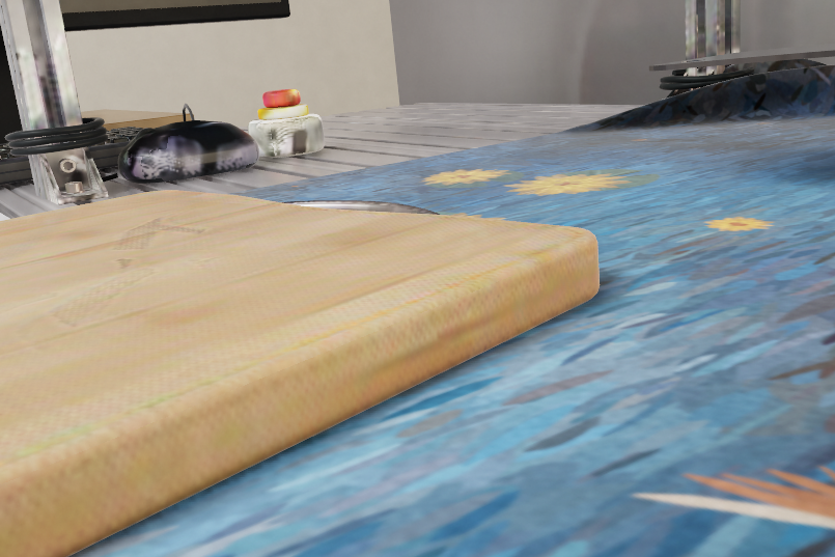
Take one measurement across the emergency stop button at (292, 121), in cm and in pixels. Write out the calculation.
Real span ≈ 5.4 cm
Edges: (247, 127), (321, 118)
Apparent span = √((321 − 247)² + (127 − 118)²) = 75 px
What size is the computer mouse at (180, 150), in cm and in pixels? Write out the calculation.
Real span ≈ 8.8 cm
Edges: (118, 160), (255, 139)
Apparent span = √((255 − 118)² + (160 − 139)²) = 139 px
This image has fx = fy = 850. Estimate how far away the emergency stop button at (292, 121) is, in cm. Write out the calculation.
Depth = focal length × real span / apparent span = 850 × 5.4 / 75 = 61.2 cm
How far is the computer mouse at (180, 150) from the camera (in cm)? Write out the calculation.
Depth = focal length × real span / apparent span = 850 × 8.8 / 139 = 53.8 cm
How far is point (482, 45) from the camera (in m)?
0.999
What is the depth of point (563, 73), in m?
0.900
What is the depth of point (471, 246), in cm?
22.2
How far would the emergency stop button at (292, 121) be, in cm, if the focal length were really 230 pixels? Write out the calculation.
Depth = focal length × real span / apparent span = 230 × 5.4 / 75 = 16.6 cm
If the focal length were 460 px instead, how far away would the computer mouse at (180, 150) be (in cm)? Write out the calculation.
Depth = focal length × real span / apparent span = 460 × 8.8 / 139 = 29.1 cm
